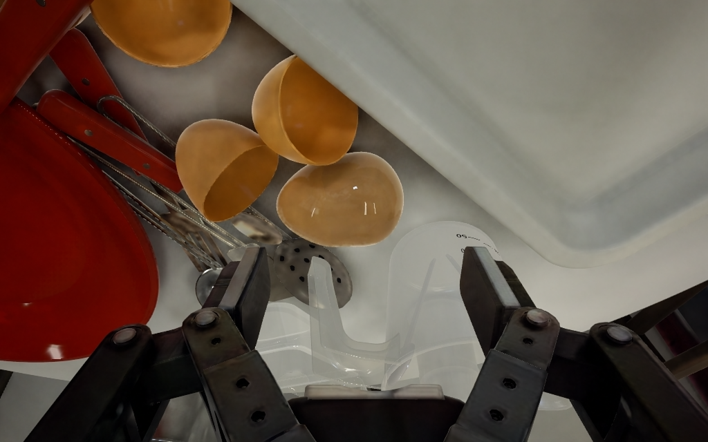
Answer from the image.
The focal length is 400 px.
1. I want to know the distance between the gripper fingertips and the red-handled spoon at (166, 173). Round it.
4in
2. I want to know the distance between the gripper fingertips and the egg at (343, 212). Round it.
1in
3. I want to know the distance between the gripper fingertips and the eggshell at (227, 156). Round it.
3in
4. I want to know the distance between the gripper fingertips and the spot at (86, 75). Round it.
6in
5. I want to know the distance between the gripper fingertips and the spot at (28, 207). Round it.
8in
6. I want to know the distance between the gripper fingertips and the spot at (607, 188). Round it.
6in
